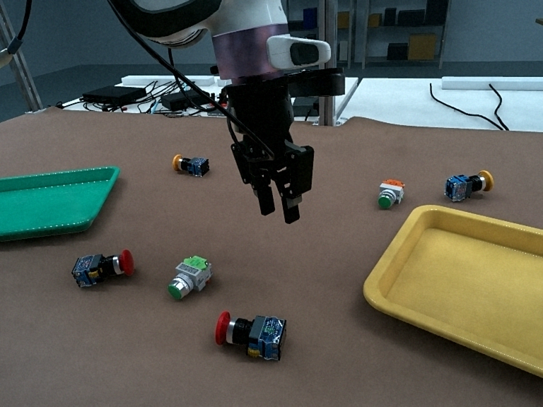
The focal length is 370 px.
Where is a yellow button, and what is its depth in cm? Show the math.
Location: (194, 169)
Edge pixels: (172, 163), (209, 167)
Span in pixels = sqrt((209 - 172)**2 + (167 - 163)**2) = 37 px
Physical span ~ 8.4 cm
Distance from the camera = focal length * physical span / span in pixels = 370 * 8.4 / 37 = 84.0 cm
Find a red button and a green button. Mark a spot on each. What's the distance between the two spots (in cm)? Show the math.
Red button: pixel (257, 339), depth ~ 41.0 cm
Green button: pixel (186, 280), depth ~ 50.8 cm
Gap in the image plane ~ 11.1 cm
Depth gap = 50.8 - 41.0 = 9.8 cm
Total distance = sqrt(gap in the image plane**2 + depth gap**2) = sqrt(11.1**2 + 9.8**2) = 14.8 cm
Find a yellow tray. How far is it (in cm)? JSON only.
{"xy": [438, 269], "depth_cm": 52.6}
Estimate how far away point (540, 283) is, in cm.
48.9
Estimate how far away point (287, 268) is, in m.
0.555
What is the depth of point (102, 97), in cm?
150.6
